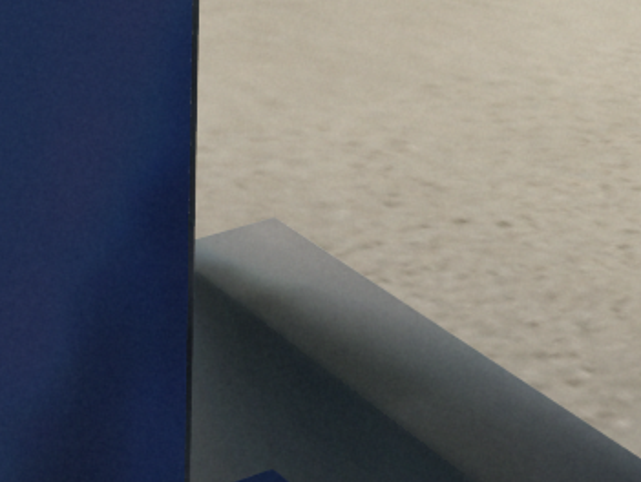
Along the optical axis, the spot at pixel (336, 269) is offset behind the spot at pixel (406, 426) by 32 millimetres.
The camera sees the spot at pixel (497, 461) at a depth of 172 millimetres.
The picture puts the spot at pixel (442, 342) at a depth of 194 millimetres.
